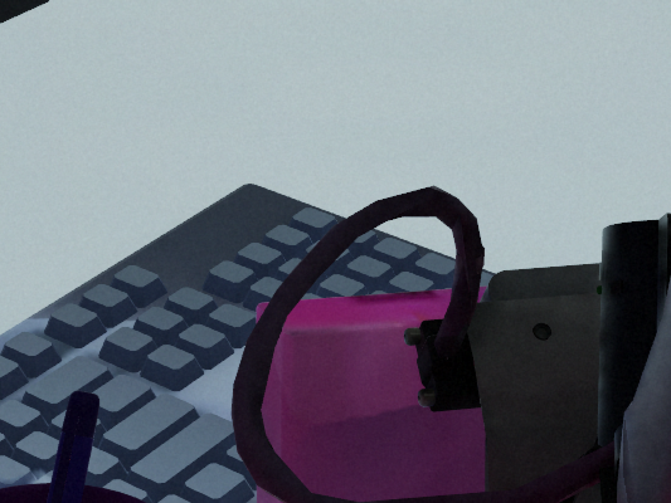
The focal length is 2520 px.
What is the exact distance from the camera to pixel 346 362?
745mm

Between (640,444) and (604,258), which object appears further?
(604,258)

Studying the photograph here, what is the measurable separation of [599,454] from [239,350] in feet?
1.505

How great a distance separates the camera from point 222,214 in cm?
104.7

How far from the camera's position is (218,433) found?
2.887 feet

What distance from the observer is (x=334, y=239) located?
0.559m

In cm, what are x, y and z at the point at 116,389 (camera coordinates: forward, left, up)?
(90.6, 7.9, -4.9)

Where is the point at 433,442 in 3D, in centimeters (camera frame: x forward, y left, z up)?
(76.4, -3.0, -5.8)

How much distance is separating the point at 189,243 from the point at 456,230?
43.0 cm

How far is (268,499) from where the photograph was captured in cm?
77.5

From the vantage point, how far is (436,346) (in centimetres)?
64.9

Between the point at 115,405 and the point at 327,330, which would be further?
the point at 115,405

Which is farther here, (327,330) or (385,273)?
(385,273)

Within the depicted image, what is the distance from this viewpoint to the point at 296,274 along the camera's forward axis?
1.815ft

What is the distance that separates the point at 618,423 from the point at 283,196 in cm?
51.8

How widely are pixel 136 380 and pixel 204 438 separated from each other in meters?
0.047

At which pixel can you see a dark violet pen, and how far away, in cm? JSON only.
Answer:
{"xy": [71, 489], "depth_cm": 68.6}

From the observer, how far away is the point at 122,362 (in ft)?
3.059
